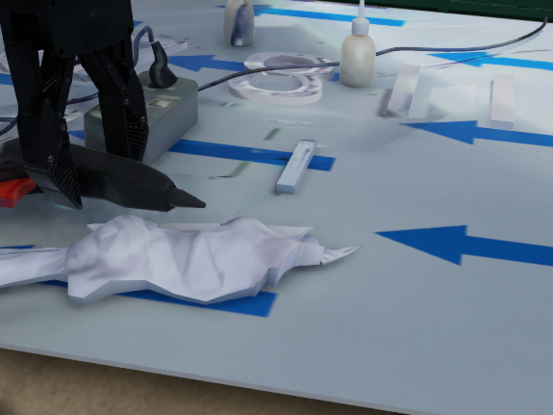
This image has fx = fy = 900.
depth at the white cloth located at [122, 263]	652 mm.
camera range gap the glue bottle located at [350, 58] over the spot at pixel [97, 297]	369 mm.
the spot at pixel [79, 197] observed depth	695 mm.
